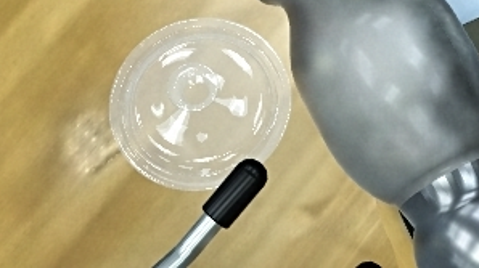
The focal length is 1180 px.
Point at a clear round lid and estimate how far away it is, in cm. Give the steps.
Location: (176, 122)
Endpoints: (117, 147), (280, 57)
Span in the image = sqrt((280 - 117)**2 + (147 - 57)**2) = 186 px
True span ~ 9.3 cm
Depth = focal length * true span / span in the image = 1180 * 9.3 / 186 = 59.0 cm
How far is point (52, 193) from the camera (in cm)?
59.5
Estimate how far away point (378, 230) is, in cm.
58.4
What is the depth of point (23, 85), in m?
0.62
